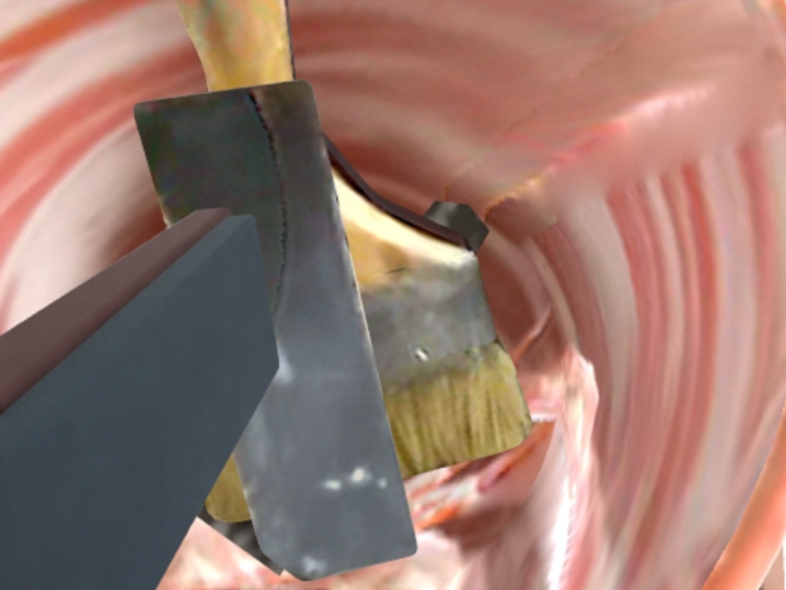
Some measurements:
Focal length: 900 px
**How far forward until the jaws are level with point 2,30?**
5.9 inches

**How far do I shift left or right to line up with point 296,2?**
Left 2.7 inches

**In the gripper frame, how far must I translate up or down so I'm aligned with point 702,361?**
Down 1.6 inches

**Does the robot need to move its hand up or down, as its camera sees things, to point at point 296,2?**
Up

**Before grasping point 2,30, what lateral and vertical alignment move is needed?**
Left 5.7 inches; up 0.8 inches

